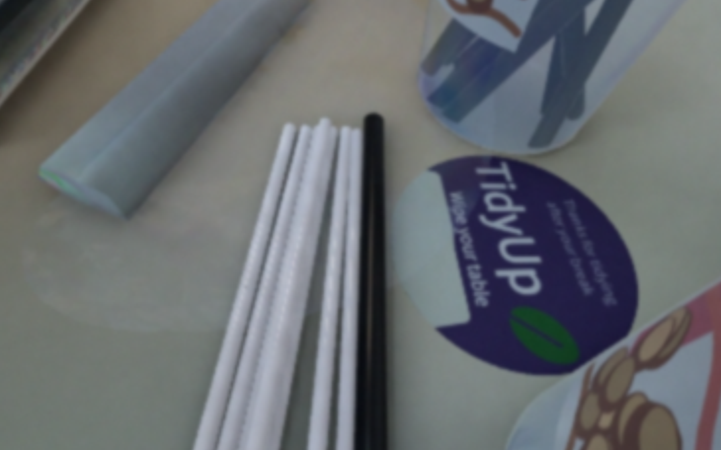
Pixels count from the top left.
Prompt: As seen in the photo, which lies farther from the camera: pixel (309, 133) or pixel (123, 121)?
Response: pixel (309, 133)

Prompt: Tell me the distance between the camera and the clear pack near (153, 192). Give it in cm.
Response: 17.6cm

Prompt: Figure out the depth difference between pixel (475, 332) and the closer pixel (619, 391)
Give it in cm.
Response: 8.0cm

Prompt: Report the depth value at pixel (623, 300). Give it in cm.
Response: 16.3cm

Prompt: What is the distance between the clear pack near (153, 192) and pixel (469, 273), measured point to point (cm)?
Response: 14.3cm

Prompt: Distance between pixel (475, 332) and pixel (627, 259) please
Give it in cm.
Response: 9.2cm

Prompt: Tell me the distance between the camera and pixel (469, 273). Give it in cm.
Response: 16.5cm

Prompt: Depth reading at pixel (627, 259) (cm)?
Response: 17.7cm

